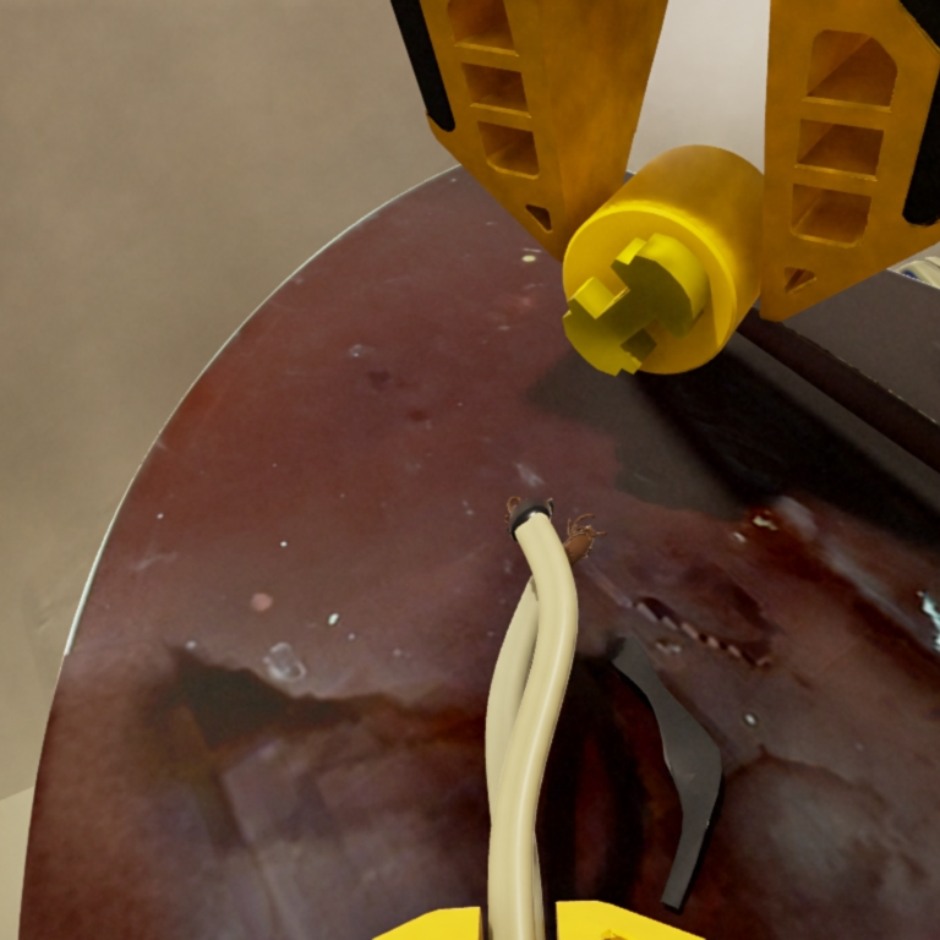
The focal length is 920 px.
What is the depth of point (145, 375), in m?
0.619
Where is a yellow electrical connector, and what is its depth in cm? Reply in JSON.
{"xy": [652, 282], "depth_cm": 14.3}
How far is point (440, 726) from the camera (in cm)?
14.2
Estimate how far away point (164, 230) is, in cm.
57.1
